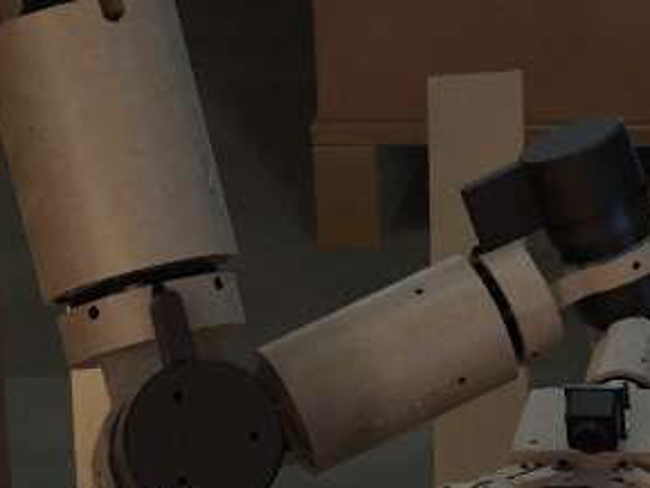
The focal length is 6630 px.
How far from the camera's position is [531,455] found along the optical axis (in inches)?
123.38

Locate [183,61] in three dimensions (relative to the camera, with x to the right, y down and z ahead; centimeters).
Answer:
(-6.9, -8.8, 321.8)

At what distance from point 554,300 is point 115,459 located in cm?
25.5

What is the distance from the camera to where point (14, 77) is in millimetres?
3201

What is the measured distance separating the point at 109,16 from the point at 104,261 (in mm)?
124

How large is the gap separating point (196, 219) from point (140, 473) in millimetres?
134

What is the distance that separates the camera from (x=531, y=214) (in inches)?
129.70

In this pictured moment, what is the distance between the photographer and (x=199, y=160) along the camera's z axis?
3204 millimetres

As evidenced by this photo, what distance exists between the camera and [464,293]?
327.0 centimetres

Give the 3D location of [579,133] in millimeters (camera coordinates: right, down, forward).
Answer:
(127, -55, 3301)

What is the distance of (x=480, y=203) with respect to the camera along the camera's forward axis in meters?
3.286

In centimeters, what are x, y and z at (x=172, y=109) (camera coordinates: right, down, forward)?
(-7.4, -6.5, 319.8)

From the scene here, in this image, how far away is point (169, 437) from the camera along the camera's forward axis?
10.313 ft

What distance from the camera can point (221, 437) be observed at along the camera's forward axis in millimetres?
3147

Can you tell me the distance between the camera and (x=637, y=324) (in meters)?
3.279
